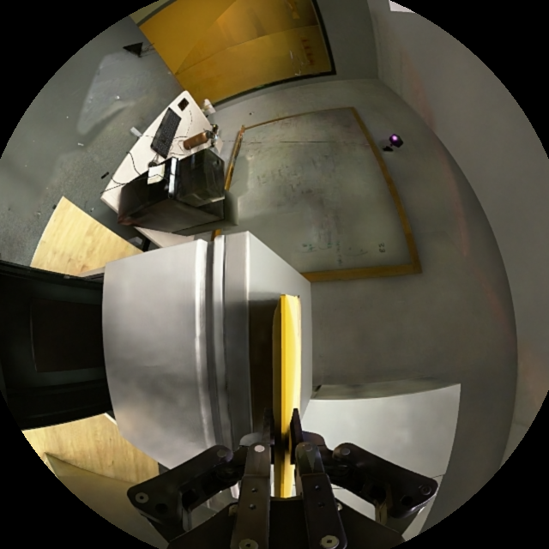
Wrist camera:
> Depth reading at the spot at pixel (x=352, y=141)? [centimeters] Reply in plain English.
The distance between the lens and the spot at pixel (x=352, y=141) is 129.3 cm.
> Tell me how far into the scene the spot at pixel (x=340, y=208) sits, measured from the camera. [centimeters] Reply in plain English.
The distance from the camera to the spot at pixel (x=340, y=208) comes out to 112.3 cm.
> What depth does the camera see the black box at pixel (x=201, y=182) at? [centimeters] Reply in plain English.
Measured from the camera, the black box at pixel (x=201, y=182) is 64.0 cm away.
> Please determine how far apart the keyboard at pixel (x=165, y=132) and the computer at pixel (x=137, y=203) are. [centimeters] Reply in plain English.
The segment joining the keyboard at pixel (x=165, y=132) and the computer at pixel (x=137, y=203) has a length of 74.0 cm.
